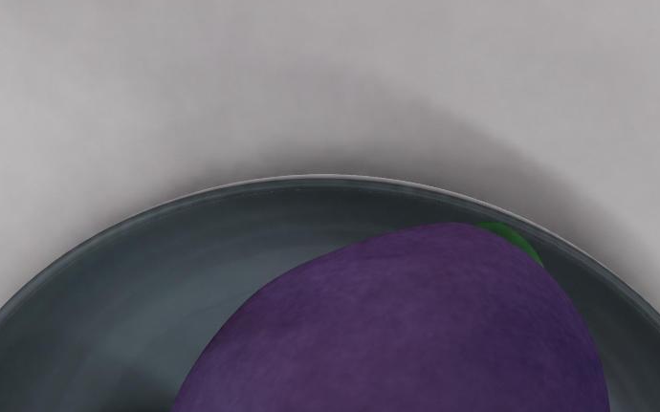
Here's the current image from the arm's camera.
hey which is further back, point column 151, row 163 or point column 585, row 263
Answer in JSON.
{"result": "point column 151, row 163"}

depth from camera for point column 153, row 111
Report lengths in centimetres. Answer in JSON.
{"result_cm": 28.3}

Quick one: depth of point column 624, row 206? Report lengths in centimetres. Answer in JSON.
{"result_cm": 27.8}

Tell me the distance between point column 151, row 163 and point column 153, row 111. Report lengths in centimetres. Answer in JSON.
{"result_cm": 1.6}

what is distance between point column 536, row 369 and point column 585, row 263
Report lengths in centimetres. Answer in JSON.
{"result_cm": 11.7}

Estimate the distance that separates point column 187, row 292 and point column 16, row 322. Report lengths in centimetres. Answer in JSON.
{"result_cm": 4.9}

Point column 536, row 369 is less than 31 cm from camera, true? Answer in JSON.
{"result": true}

